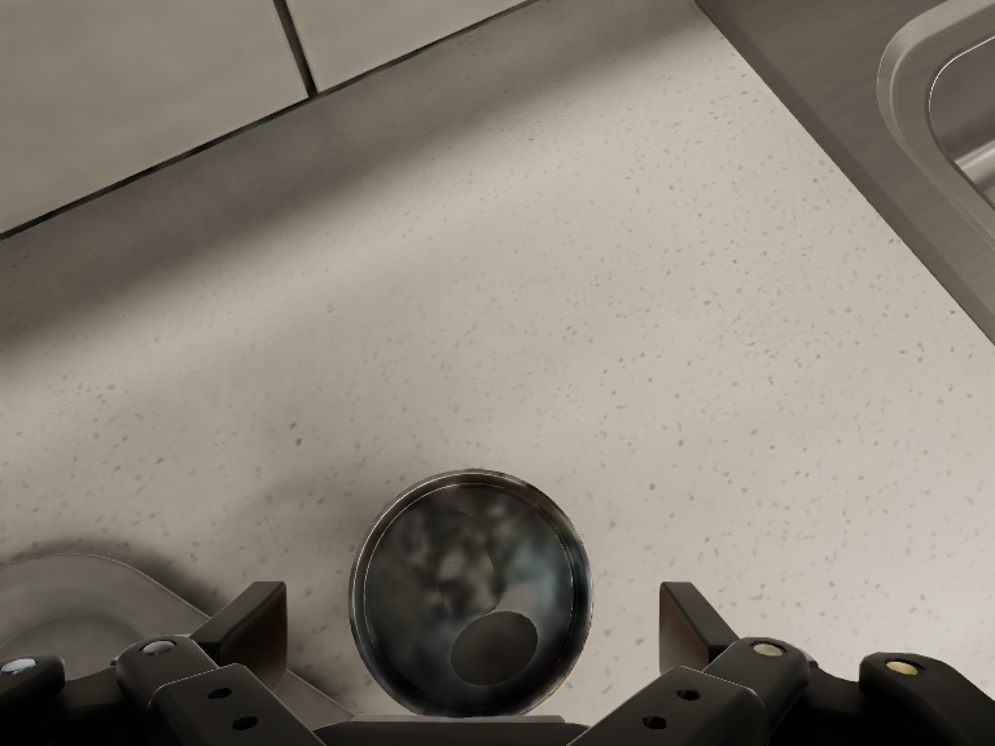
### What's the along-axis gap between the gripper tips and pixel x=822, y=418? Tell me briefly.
That'd be 10.2 centimeters.

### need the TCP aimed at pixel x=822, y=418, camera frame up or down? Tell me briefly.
Go up.

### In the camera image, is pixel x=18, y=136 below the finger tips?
No.

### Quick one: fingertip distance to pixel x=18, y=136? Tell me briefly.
That's about 24.8 centimeters.

